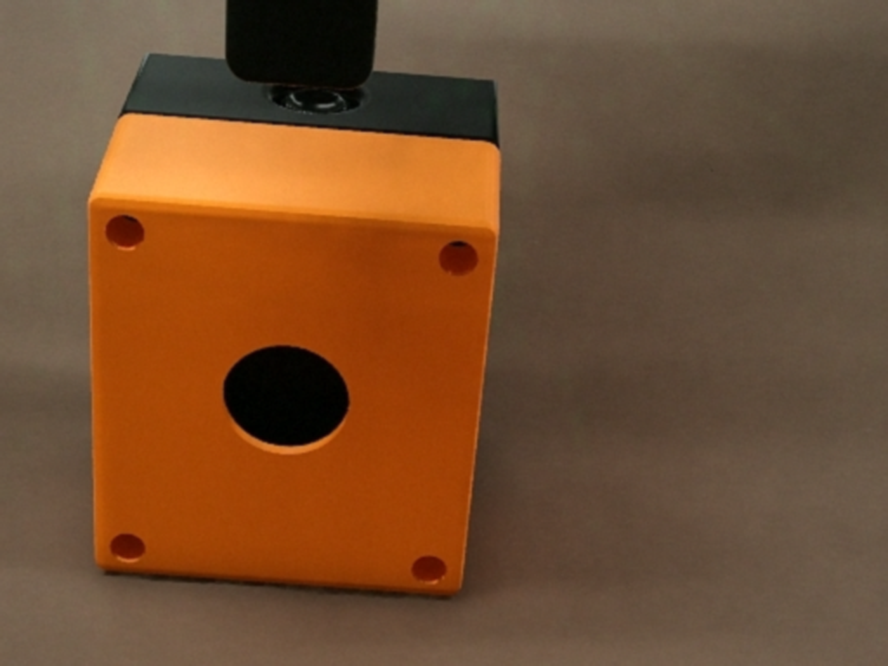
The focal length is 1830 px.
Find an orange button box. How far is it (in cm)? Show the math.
Position in the image: (261, 245)
Edges: (90, 308), (487, 340)
Apparent size = √((487 - 90)² + (340 - 308)²) = 398 px
True size ≈ 6.8 cm
Distance from the camera = focal length · true size / apparent size = 1830 · 6.8 / 398 = 31.3 cm
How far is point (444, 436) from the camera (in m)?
0.323
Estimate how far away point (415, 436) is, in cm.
32.3
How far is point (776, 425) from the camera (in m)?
0.404
